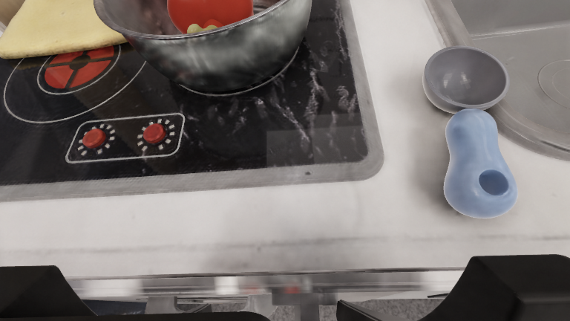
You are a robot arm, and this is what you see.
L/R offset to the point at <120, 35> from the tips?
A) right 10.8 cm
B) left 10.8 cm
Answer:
B
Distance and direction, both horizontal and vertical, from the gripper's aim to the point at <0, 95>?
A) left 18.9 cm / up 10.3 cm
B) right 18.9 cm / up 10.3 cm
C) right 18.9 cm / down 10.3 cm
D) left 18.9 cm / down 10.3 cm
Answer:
A
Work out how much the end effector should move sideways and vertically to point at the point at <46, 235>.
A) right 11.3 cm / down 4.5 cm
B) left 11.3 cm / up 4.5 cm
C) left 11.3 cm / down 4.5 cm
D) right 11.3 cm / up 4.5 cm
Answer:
B
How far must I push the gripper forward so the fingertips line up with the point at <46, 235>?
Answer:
0.7 cm
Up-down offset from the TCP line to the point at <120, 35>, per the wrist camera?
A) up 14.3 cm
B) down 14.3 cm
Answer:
A
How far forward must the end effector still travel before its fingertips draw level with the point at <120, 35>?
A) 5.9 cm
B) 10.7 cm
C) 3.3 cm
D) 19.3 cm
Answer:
B
